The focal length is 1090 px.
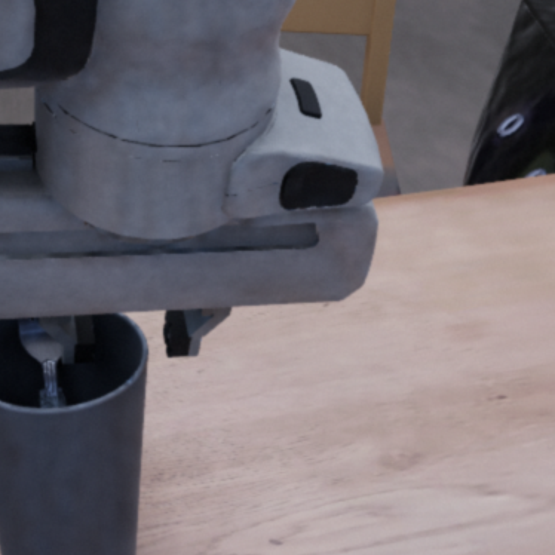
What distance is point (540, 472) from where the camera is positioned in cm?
68.6

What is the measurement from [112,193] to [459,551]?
347 mm

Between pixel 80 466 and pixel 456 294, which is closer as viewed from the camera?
pixel 80 466

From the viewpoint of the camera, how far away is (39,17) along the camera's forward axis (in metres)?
0.313

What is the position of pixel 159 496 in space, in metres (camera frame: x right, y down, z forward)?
(-0.071, 0.132, 0.649)

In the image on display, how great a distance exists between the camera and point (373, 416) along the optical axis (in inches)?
28.51

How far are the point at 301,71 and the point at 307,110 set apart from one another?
1.08 inches

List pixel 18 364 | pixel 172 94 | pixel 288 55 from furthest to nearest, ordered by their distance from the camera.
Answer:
pixel 18 364 > pixel 288 55 > pixel 172 94

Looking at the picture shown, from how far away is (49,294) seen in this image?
1.473ft

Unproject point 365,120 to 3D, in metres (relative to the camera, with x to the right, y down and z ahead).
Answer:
(0.035, -0.062, 0.433)

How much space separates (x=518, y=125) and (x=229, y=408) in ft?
2.394

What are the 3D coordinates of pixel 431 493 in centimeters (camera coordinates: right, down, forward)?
(9.4, 13.3, 66.5)

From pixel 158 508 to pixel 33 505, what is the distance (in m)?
0.149

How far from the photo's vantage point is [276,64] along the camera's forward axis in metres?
0.385

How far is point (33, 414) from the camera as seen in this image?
1.529 feet

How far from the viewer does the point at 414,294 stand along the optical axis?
0.853 metres

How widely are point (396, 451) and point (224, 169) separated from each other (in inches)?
14.03

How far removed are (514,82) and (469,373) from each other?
69.3 centimetres

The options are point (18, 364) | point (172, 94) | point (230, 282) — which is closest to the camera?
point (172, 94)

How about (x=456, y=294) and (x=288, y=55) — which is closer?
(x=288, y=55)

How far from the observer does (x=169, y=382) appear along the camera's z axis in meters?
0.743

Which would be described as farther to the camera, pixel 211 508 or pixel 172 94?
pixel 211 508

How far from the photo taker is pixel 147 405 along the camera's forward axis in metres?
0.720
